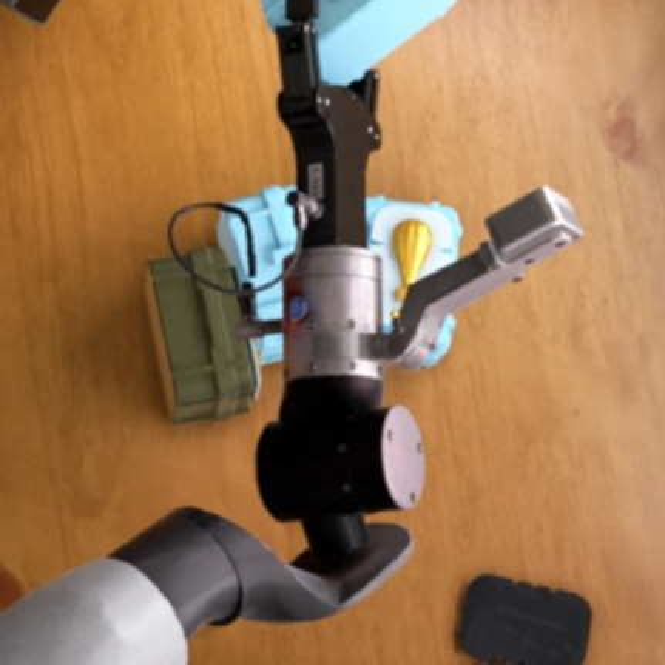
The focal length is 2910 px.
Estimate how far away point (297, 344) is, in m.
1.62
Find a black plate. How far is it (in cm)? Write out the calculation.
Pixel: (485, 619)
Edge pixels: (461, 612), (589, 635)
Apparent size = √((589 - 461)² + (635 - 612)²) = 130 px
Actual size ≈ 8.0 cm
Depth = focal length × actual size / apparent size = 2910 × 8.0 / 130 = 179.1 cm
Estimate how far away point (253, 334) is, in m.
1.66
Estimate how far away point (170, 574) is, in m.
1.49
